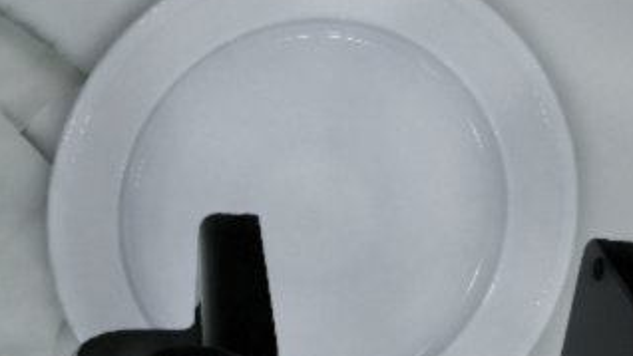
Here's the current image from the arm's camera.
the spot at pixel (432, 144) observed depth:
53.0 cm
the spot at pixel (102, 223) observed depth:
50.4 cm
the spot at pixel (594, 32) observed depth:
53.7 cm
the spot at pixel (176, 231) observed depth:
51.7 cm
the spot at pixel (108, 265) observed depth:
50.7 cm
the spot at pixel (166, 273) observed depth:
51.9 cm
